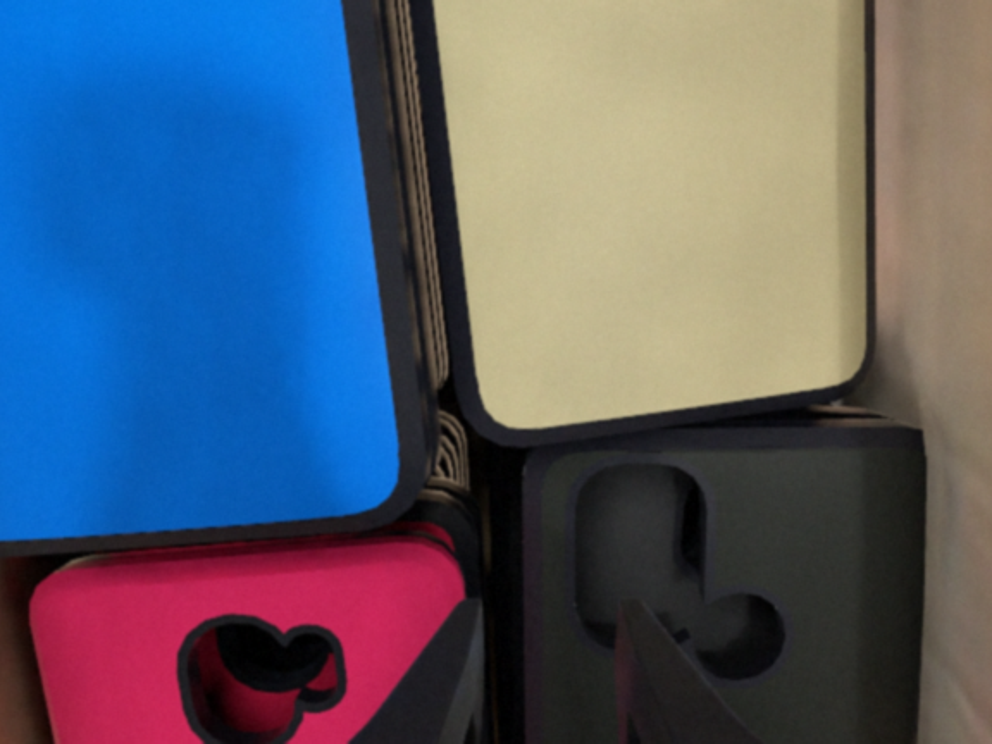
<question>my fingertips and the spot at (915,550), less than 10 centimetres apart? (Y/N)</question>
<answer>Y</answer>
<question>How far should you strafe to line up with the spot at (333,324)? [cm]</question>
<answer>left by 3 centimetres</answer>
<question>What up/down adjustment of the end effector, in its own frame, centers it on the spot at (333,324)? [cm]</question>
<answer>up by 4 centimetres</answer>
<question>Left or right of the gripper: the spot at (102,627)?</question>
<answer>left</answer>
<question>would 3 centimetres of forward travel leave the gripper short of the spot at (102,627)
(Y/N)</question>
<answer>N</answer>
